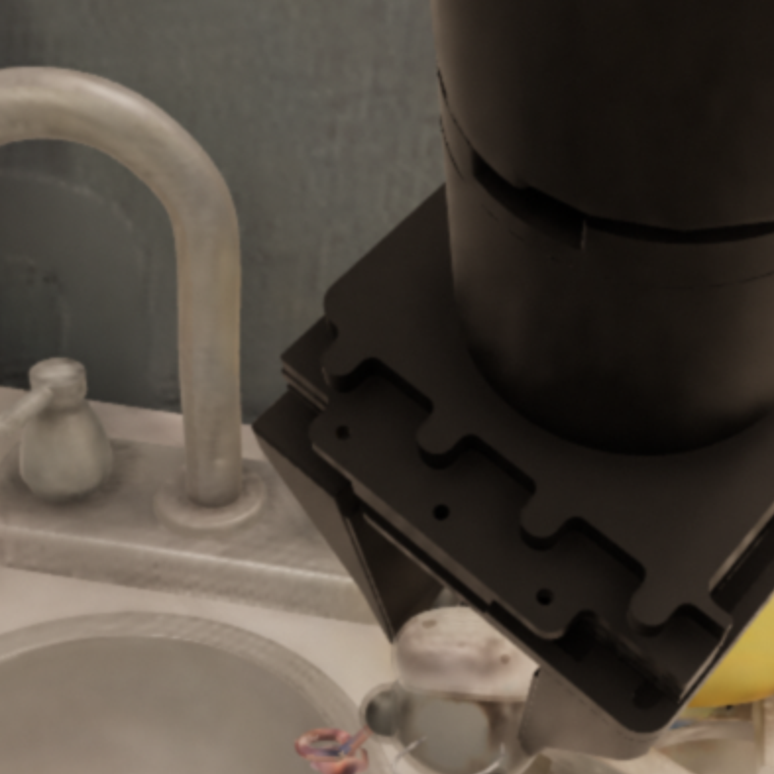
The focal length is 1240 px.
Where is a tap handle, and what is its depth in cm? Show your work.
Pixel: (59, 411)
Opposite edges: (29, 370), (72, 500)
Span in the image = √((72 - 29)² + (500 - 370)²) = 137 px
Actual span ≈ 4.6 cm
Depth = focal length × actual span / span in the image = 1240 × 4.6 / 137 = 41.6 cm
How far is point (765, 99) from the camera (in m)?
0.11
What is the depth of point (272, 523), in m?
0.42
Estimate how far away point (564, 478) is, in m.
0.18
